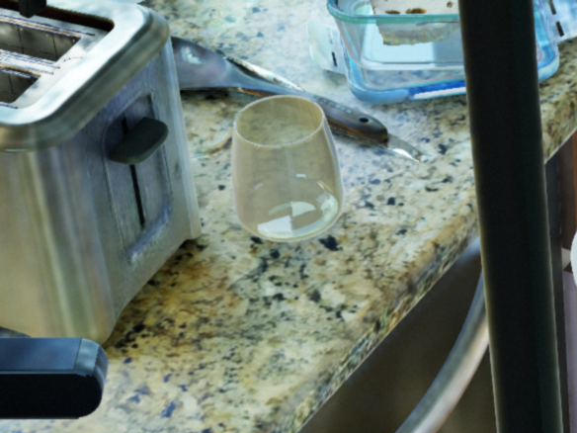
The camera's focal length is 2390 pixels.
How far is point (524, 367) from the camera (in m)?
1.048
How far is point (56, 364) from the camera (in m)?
1.152
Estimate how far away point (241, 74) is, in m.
1.939
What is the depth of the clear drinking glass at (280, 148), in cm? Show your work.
True span ≈ 11.0 cm
Edge pixels: (272, 95), (296, 241)
Span in the image = √((296 - 272)² + (241 - 95)²) = 148 px
Depth = focal length · true span / span in the image = 2390 · 11.0 / 148 = 177.6 cm
